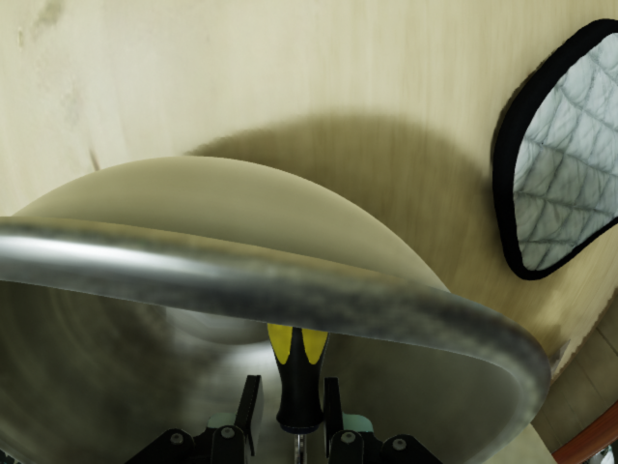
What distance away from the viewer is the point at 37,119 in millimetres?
102

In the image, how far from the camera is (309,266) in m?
0.021

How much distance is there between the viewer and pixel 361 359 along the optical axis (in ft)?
0.542

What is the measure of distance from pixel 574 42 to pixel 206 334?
11.15 inches

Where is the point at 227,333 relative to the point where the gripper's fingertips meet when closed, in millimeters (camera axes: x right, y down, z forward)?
(-45, -14, 46)

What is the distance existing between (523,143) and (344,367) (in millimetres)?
159

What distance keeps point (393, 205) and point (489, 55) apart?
0.308ft

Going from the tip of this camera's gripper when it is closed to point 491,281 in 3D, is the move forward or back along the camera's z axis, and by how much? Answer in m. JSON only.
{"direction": "forward", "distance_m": 0.055}

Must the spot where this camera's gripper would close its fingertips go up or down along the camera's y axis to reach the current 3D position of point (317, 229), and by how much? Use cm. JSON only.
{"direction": "up", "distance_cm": 8.1}

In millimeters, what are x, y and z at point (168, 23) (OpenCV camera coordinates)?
(-58, -85, 95)

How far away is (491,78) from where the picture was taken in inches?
4.74

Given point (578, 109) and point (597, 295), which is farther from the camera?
point (597, 295)

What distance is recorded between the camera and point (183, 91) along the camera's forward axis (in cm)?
11.2

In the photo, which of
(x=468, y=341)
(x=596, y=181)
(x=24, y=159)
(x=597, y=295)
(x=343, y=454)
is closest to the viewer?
(x=468, y=341)

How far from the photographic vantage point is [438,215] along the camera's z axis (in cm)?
15.9

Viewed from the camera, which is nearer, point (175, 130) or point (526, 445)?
point (175, 130)

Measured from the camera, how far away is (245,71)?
111mm

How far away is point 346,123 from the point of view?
128 mm

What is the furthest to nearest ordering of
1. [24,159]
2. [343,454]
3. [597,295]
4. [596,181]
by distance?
[597,295] → [596,181] → [24,159] → [343,454]

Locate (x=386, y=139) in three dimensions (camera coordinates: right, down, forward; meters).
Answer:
(0.036, -0.043, 0.134)

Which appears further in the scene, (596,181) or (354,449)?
(596,181)

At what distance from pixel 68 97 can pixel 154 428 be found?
0.197 metres

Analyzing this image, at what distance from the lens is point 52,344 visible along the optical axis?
0.111 metres

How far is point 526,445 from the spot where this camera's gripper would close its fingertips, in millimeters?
189

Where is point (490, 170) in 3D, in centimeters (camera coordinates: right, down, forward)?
(10.1, -3.4, 14.7)

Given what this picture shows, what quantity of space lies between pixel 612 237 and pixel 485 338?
334 millimetres
